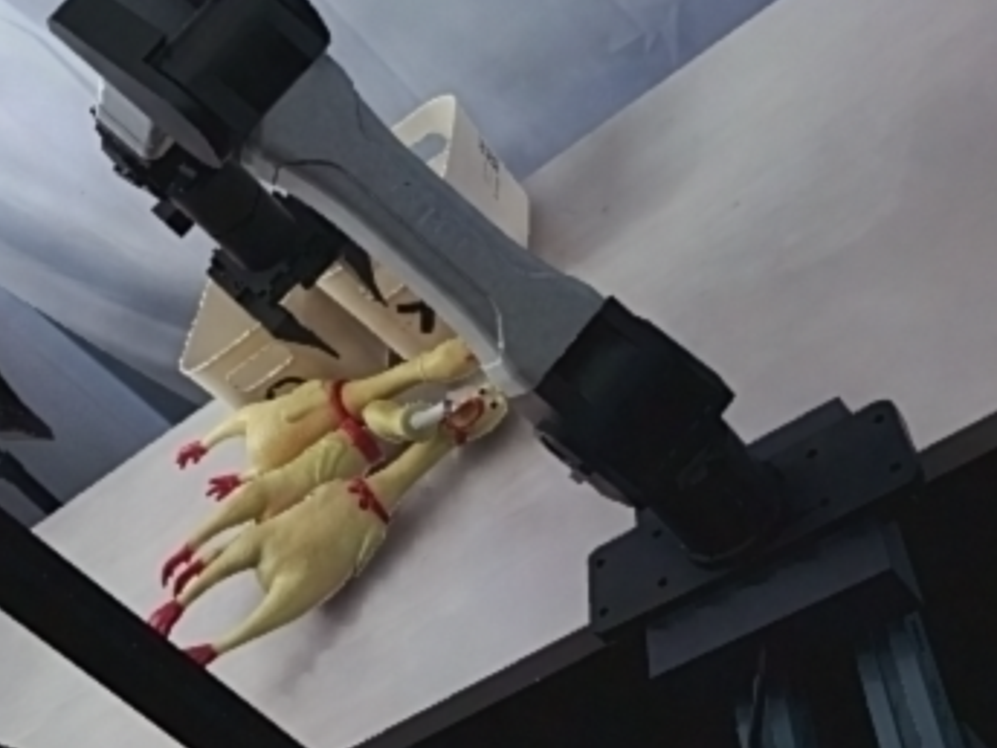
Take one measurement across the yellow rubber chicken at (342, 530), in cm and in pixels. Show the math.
True span ≈ 7.7 cm
Endpoints: (315, 490), (365, 565)
Apparent span = √((365 - 315)² + (565 - 490)²) = 90 px
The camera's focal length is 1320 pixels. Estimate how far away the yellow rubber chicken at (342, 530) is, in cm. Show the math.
Distance = focal length · true span / apparent span = 1320 · 7.7 / 90 = 112.9 cm
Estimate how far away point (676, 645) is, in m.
0.71
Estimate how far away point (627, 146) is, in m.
1.33
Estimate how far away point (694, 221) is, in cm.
113.1
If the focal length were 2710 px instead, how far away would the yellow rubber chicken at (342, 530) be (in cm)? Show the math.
Distance = focal length · true span / apparent span = 2710 · 7.7 / 90 = 231.9 cm
